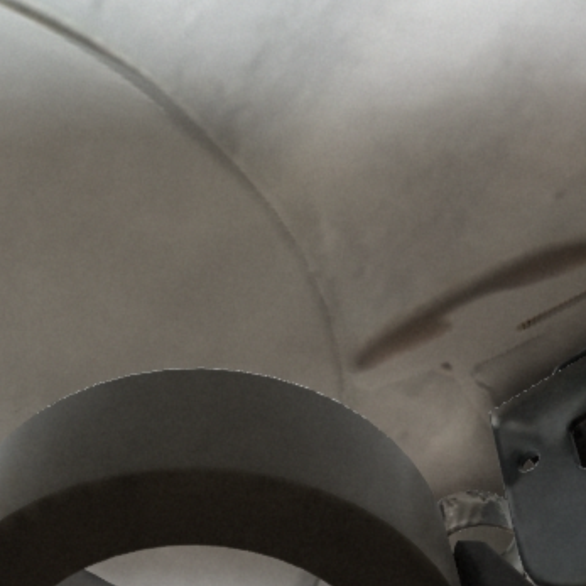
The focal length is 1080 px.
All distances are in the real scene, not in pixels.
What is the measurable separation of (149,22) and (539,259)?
0.073m

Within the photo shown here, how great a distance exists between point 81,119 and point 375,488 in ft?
0.291

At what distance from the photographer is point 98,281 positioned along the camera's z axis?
17.6 cm

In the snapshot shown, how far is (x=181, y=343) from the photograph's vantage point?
0.182 meters

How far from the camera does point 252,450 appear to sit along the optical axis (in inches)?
3.64

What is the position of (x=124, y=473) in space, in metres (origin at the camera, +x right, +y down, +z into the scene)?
(-0.014, 0.015, 0.089)

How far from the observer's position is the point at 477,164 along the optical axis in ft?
0.555

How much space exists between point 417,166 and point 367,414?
4.7cm

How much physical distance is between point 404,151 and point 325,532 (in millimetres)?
87

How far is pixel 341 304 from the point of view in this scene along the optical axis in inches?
7.09

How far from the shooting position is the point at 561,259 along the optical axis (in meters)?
0.178

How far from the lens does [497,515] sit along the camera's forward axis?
194 mm

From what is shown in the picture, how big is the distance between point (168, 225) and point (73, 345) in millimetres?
28

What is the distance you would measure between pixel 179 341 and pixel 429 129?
2.15 inches

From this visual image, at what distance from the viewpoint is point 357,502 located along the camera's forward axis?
0.303ft

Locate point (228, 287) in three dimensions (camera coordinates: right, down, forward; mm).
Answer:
(-11, -1, 178)

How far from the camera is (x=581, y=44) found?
0.161 metres

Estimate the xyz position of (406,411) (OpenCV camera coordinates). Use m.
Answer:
(0.020, 0.020, 0.191)
